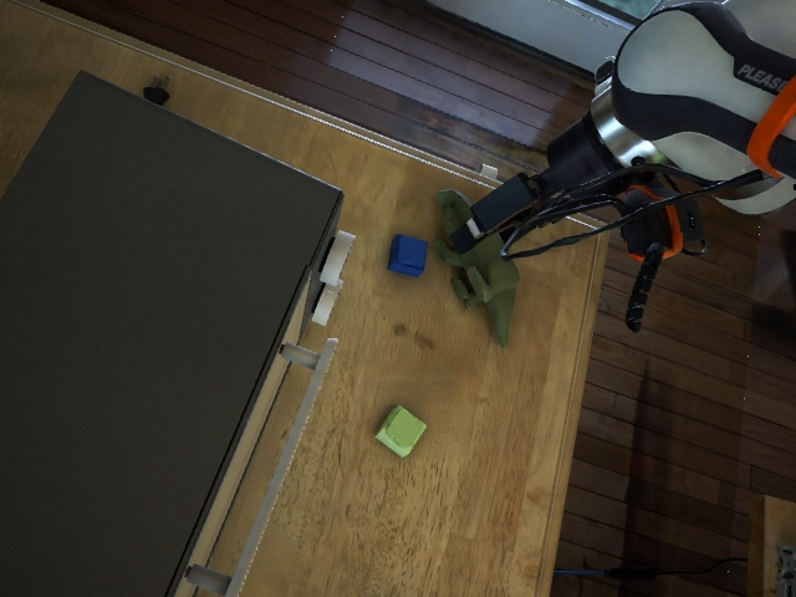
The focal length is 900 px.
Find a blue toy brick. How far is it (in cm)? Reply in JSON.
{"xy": [402, 256], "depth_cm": 86.2}
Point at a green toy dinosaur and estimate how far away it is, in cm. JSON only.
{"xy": [489, 289], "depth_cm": 85.7}
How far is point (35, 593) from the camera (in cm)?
51.5
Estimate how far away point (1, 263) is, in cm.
56.9
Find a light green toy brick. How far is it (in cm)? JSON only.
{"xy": [407, 435], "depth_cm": 80.4}
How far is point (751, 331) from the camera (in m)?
2.135
